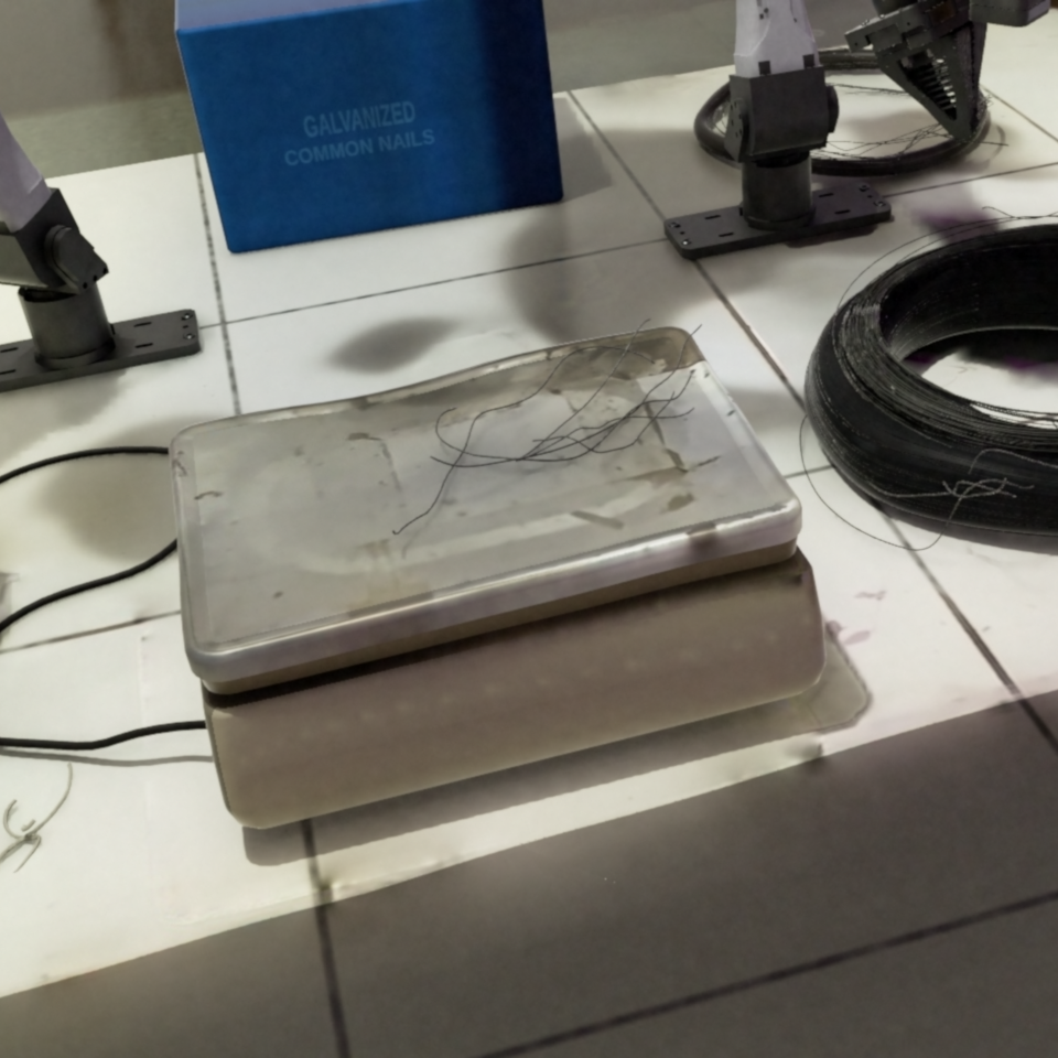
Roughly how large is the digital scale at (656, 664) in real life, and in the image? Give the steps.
Real size ≈ 33.4 cm
Edge pixels: (212, 758), (821, 612)
Apparent size = √((821 − 212)² + (758 − 612)²) = 626 px
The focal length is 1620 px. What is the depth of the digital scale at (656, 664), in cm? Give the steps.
Distance = focal length × real size / apparent size = 1620 × 33.4 / 626 = 86.4 cm
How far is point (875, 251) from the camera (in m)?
1.419
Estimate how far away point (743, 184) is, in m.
1.442
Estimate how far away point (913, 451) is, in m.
1.061
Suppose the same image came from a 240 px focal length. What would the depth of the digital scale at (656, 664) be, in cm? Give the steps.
Distance = focal length × real size / apparent size = 240 × 33.4 / 626 = 12.8 cm
